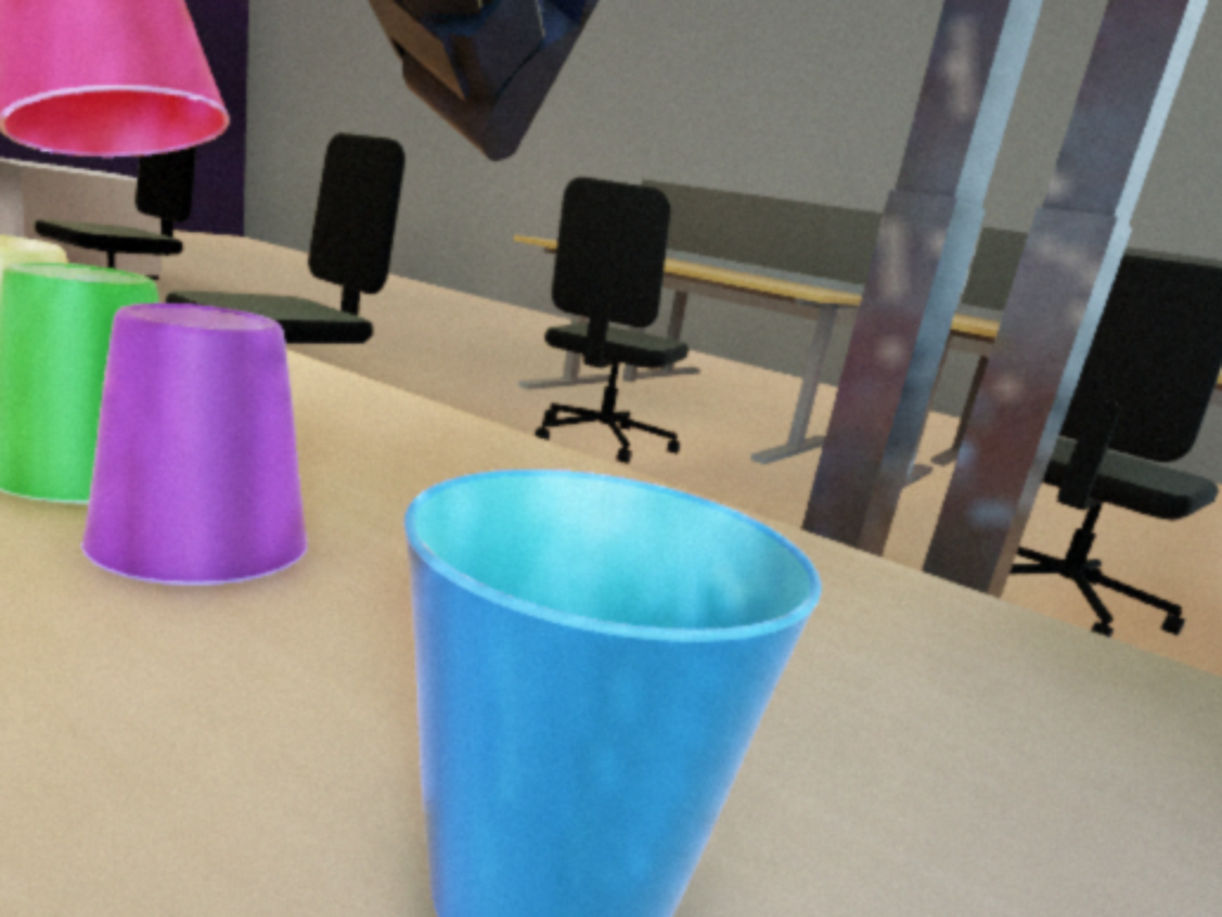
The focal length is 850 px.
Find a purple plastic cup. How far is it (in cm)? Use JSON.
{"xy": [233, 467], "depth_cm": 28.4}
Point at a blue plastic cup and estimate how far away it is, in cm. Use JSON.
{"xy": [541, 690], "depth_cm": 12.9}
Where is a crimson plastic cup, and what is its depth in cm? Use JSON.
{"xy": [107, 81], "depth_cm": 28.0}
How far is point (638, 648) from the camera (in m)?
0.123
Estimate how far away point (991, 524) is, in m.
0.574
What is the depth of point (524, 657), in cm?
12.7
